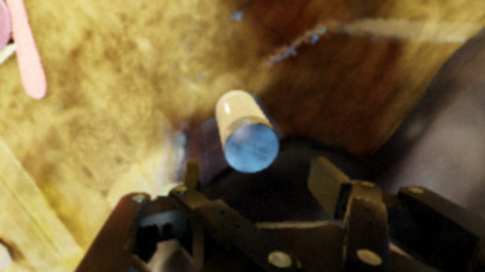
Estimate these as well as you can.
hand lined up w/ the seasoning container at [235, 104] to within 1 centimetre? No
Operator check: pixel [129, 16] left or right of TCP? Left
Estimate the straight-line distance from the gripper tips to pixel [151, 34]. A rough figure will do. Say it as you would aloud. Sixteen centimetres
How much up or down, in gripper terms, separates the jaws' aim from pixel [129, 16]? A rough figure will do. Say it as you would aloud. Ten centimetres up
